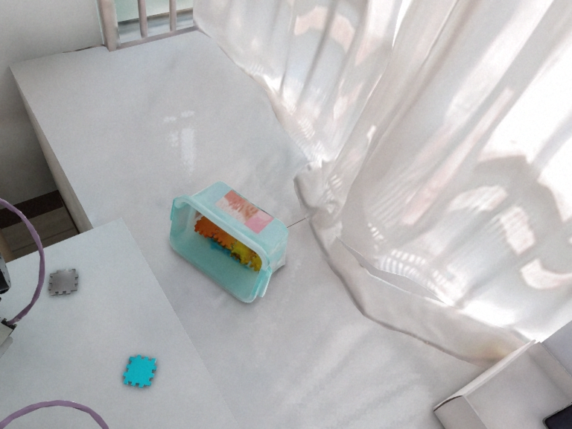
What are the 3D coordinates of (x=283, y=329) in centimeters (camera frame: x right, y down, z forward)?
(-0.6, 25.2, 96.2)

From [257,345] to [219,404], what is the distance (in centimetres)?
16.7

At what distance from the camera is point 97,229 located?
36.99 inches

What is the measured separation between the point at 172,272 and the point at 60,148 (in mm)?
461

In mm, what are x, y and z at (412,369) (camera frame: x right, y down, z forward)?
(276, 339, 962)

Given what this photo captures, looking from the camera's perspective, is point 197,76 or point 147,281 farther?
point 197,76

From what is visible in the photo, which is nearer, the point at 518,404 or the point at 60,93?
the point at 518,404

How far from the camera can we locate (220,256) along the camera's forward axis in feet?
3.381

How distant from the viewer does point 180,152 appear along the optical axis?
119.1 cm

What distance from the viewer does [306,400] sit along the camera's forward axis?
888 mm

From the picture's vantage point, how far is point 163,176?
3.729ft

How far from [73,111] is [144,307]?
65.2cm

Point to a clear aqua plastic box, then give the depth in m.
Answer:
[254,228], 0.905 m

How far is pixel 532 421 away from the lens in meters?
0.859

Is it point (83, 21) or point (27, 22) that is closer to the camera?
point (27, 22)

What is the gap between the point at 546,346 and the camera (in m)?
0.904

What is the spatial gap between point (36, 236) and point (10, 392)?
31.3 centimetres

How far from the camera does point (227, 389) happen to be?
2.867ft
